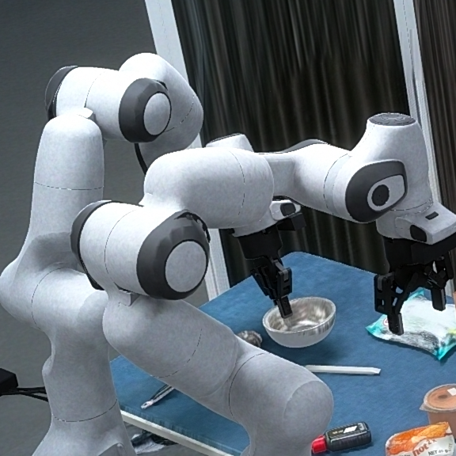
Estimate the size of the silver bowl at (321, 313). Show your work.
Actual span: about 13.0 cm
Edge pixels: (262, 322), (333, 322)
Span in pixels = 333 - 262 = 71 px
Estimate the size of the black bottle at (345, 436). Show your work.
Actual span: about 7.9 cm
Edge pixels: (324, 442), (370, 431)
Span in pixels = sqrt((370 - 324)^2 + (442 - 431)^2) = 47 px
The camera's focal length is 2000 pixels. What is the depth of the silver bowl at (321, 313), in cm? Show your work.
Depth = focal length * actual span / span in pixels = 2000 * 13.0 / 71 = 366.2 cm
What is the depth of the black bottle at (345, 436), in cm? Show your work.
Depth = focal length * actual span / span in pixels = 2000 * 7.9 / 47 = 336.2 cm
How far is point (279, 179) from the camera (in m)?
2.881
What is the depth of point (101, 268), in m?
2.621
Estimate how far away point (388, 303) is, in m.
2.970
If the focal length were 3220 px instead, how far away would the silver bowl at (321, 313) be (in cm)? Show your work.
Depth = focal length * actual span / span in pixels = 3220 * 13.0 / 71 = 589.6 cm
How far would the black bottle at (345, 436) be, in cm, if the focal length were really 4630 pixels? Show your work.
Depth = focal length * actual span / span in pixels = 4630 * 7.9 / 47 = 778.2 cm
